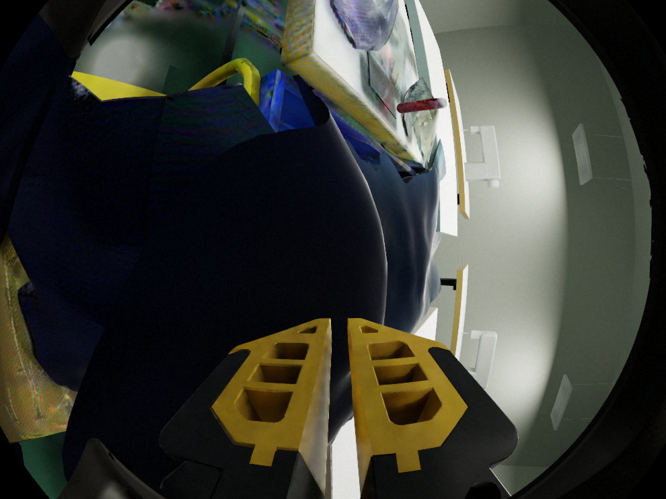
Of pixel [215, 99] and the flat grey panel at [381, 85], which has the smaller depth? Pixel [215, 99].
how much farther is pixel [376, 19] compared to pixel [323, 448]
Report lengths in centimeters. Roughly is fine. 21 cm.
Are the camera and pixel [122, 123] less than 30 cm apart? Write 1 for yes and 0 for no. 1
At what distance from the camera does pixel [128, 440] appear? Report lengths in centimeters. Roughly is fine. 7 cm.
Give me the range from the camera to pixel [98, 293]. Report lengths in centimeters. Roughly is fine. 14 cm.
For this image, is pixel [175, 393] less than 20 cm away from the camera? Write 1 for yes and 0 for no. 1
